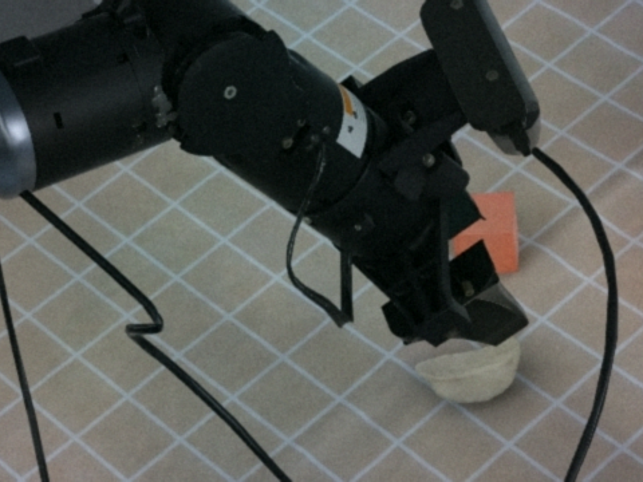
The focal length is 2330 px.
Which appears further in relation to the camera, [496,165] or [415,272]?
[496,165]

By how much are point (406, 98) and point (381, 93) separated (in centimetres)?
1.3

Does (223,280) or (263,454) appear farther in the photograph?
(223,280)

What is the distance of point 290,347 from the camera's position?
52.73 inches

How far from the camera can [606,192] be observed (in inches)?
54.58

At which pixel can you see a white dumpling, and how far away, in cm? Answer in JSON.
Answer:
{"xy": [498, 370], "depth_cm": 127.8}

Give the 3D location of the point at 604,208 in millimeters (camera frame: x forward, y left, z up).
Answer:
(1377, -167, 19)

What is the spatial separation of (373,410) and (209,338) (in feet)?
0.38

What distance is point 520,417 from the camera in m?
1.28

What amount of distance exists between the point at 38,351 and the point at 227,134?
18.34 inches

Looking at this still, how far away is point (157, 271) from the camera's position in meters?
1.39

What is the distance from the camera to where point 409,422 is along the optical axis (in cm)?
129.1

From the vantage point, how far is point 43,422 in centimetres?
132.6

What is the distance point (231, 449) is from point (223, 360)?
0.213 ft

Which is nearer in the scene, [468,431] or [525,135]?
[525,135]

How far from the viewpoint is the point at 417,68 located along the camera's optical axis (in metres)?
1.01

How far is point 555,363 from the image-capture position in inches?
51.40

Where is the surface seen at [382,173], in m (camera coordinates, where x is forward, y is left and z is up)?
(0.999, -0.026, 0.029)
